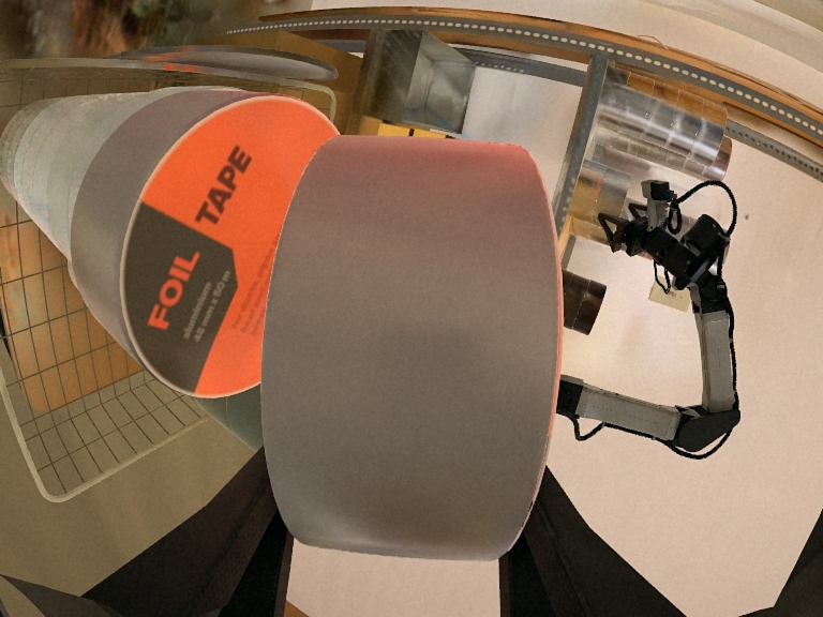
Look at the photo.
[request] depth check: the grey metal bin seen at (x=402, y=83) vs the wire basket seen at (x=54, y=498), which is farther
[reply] The grey metal bin.
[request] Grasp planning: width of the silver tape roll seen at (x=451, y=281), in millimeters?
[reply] Roughly 51 millimeters.
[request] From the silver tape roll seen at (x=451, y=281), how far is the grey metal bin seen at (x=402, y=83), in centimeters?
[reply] Roughly 85.9 centimeters.
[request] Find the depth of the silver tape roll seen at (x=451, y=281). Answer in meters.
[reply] Roughly 0.070 meters.
